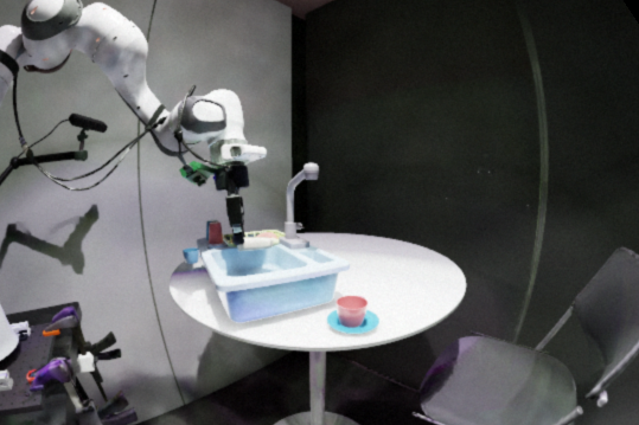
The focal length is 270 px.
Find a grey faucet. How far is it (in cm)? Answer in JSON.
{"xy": [289, 242], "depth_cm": 63.8}
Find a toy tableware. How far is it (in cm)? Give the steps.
Location: (352, 306)
Edge pixels: (336, 311), (366, 311)
Span in the image = 366 − 336 = 30 px
Actual span ≈ 5.1 cm
Depth = focal length × actual span / span in the image = 270 × 5.1 / 30 = 45.9 cm
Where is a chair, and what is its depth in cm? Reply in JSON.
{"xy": [471, 399], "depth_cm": 52.3}
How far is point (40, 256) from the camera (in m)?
0.75
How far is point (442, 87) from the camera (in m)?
1.10
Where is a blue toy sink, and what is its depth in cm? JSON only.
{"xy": [225, 278], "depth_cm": 44.0}
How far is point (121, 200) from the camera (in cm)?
101.9
